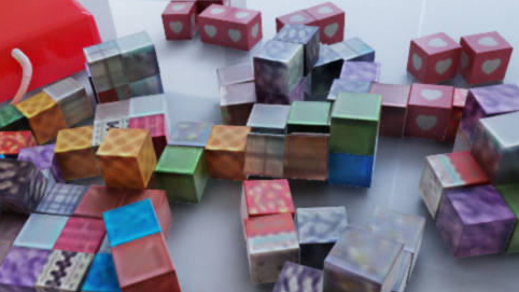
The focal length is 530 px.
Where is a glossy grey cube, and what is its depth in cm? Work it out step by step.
Location: (515, 157)
Edges: (499, 115), (513, 181)
Size in the image = sqrt((513 - 499)^2 + (181 - 115)^2) = 67 px
Real size: about 2.8 cm
Distance from the camera = focal length * real size / size in the image = 530 * 2.8 / 67 = 22.1 cm
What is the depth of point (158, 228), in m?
0.199
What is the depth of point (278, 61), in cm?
27.1
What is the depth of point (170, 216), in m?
0.255
